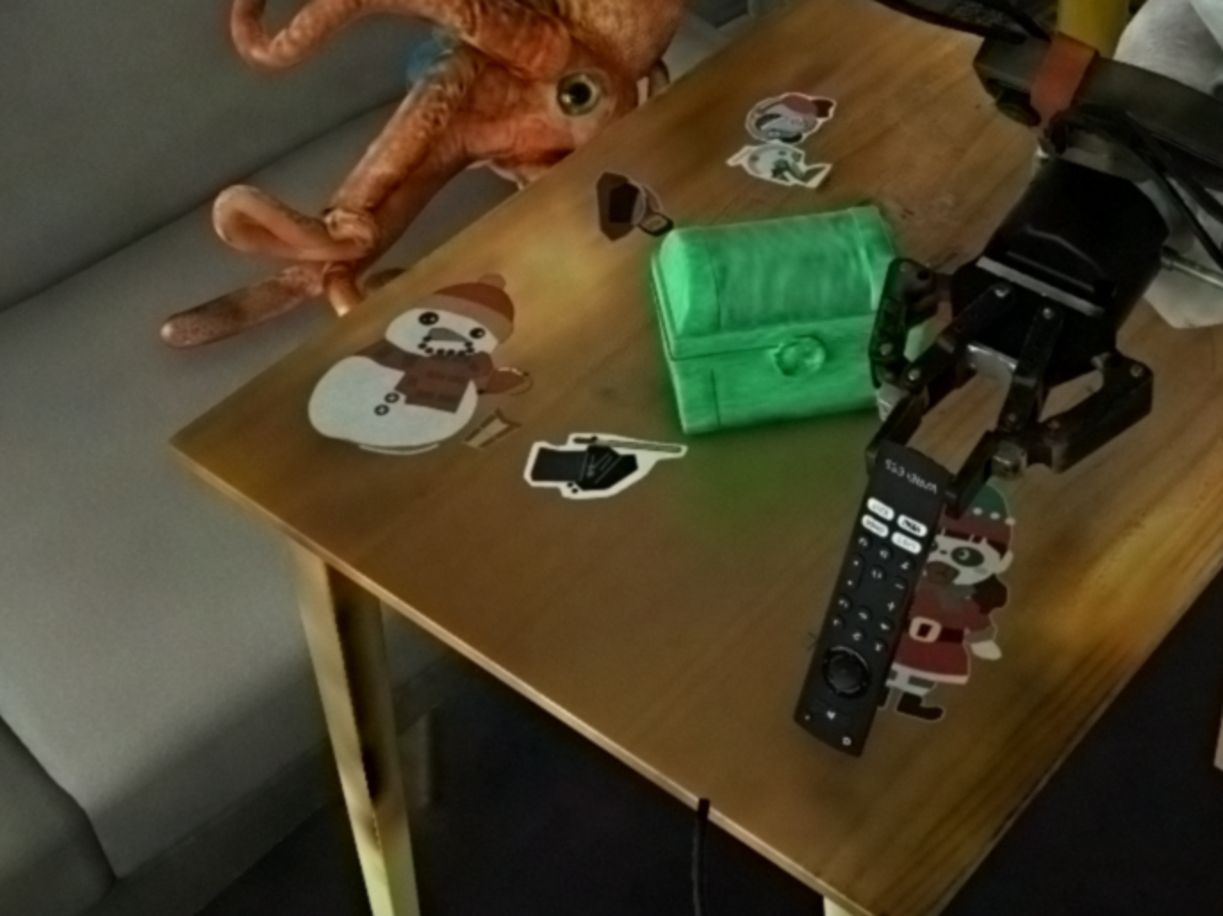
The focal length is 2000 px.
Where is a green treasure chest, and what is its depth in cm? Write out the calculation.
Location: (749, 359)
Endpoints: (768, 219), (798, 418)
Size in the image = √((798 - 768)² + (418 - 219)²) = 201 px
Physical size ≈ 11.4 cm
Distance from the camera = focal length · physical size / size in the image = 2000 · 11.4 / 201 = 113.4 cm
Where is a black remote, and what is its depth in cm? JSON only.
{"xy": [911, 478], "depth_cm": 86.3}
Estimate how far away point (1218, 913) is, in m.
1.487
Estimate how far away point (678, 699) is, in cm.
97.1
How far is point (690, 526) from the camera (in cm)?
105.2
